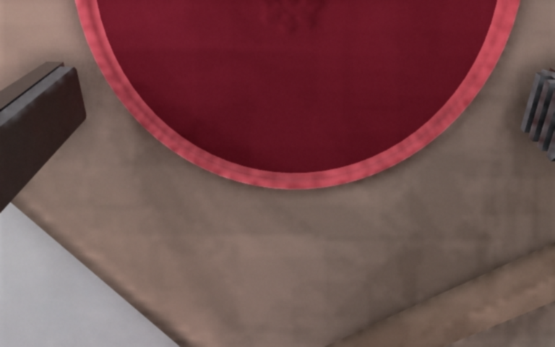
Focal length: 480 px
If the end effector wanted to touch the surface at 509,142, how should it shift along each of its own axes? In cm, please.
right 5.1cm, down 1.7cm and forward 1.3cm
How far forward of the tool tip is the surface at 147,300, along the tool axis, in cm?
1.3cm
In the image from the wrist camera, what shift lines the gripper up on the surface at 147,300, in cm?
left 4.6cm and down 7.3cm
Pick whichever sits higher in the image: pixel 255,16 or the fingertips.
pixel 255,16
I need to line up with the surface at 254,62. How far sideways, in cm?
left 1.1cm
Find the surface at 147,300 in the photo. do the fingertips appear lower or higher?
higher
